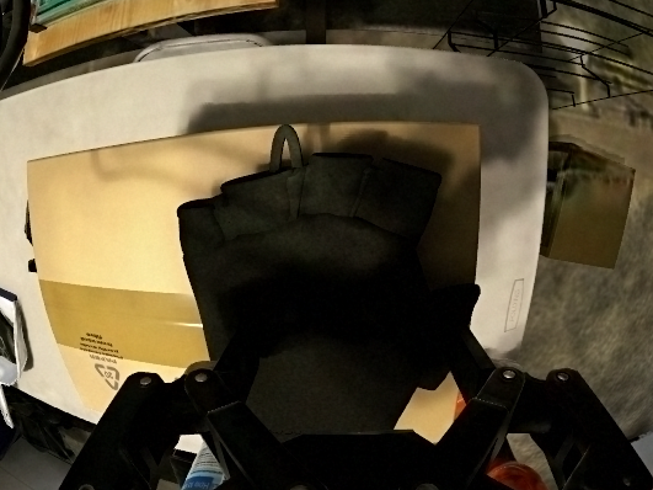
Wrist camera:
[request] Determine the lateral and vertical displacement of the end effector required to align it with the spot at pixel (194, 484) in the gripper's own frame. Tell me briefly.
[reply] Approximately 17.9 cm to the left and 27.5 cm down.
[request] For the spot at pixel (210, 110), what's the left/right correction for the gripper? Tell me briefly.
[reply] From here, 15.5 cm to the left.
[request] Compute the distance along the gripper's forward axis from the finger tips to the spot at pixel (210, 110). Tell me briefly.
[reply] Something like 22.4 cm.
[request] Along the gripper's forward direction, how far do the fingertips have left to the spot at pixel (315, 60)? Tell me briefly.
[reply] About 22.4 cm.
[request] Sideways move to line up with the spot at pixel (315, 60), please. Tell me briefly.
[reply] From here, 3.6 cm to the left.
